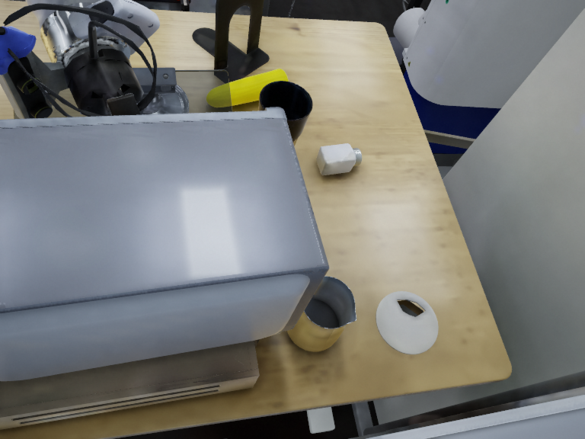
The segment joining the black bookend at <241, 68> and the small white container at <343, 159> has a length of 0.276m.
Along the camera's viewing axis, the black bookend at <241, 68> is 0.862m out.
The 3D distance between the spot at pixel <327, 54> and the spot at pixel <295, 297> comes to 0.644m.
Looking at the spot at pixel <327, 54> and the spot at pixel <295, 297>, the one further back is the spot at pixel <327, 54>.
